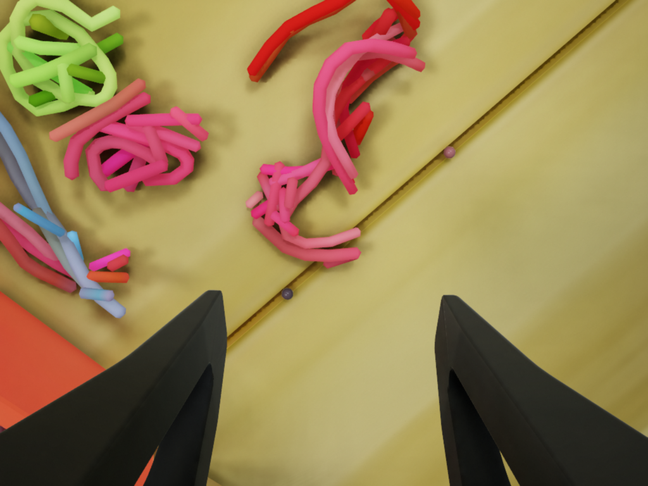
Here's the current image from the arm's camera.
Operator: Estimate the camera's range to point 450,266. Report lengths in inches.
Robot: 11.8in
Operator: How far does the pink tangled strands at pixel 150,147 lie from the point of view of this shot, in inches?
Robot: 8.8in
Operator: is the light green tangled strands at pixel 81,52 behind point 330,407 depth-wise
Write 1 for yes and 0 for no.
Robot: 0
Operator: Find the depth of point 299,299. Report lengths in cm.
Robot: 28.3cm
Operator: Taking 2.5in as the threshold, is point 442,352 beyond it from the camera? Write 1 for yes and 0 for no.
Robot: 1
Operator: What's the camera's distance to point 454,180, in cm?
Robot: 28.1cm
